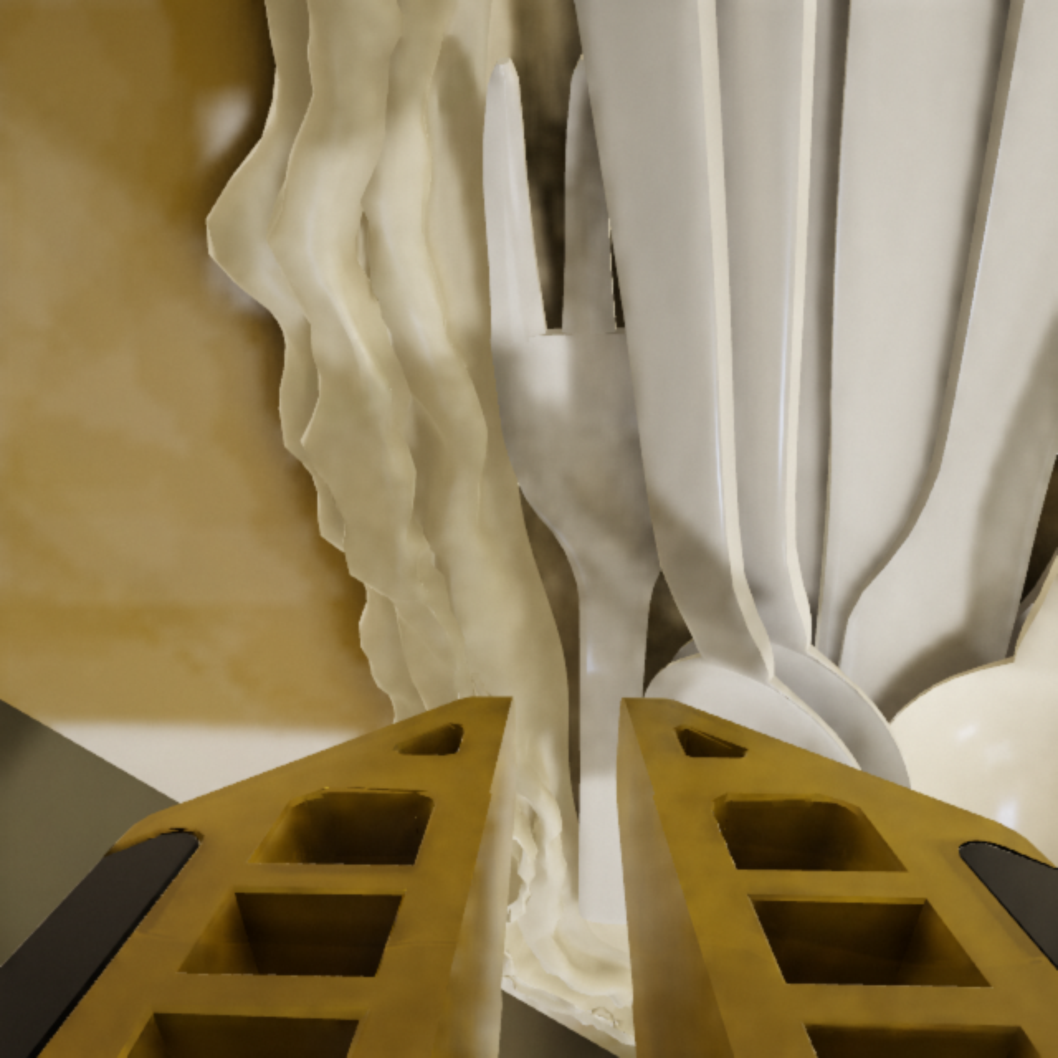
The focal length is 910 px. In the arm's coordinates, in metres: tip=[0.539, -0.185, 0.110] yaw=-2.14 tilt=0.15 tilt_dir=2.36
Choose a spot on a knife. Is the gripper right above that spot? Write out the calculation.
Knife: pixel (886, 306)
Where the gripper would land: (571, 594)
Gap right in the picture ≈ 0.026 m
Gap up in the picture ≈ 0.041 m
Picture right, in the arm's axes = (cos(yaw), sin(yaw)) = (cos(-2.14), sin(-2.14)) = (-0.539, -0.842)
Picture up, in the arm's axes = (-sin(yaw), cos(yaw)) = (0.842, -0.539)
Move = gap right × picture right + gap up × picture up = 0.026 × (-0.539, -0.842) + 0.041 × (0.842, -0.539) = (0.021, -0.044) m
Target = tip + move = (0.539, -0.185) + (0.021, -0.044) = (0.560, -0.229) m
Distance to move = √(0.021² + (-0.044)²) = 0.049 m
Lined up (within 0.02 m)? 0.049 ≥ 0.02, so no
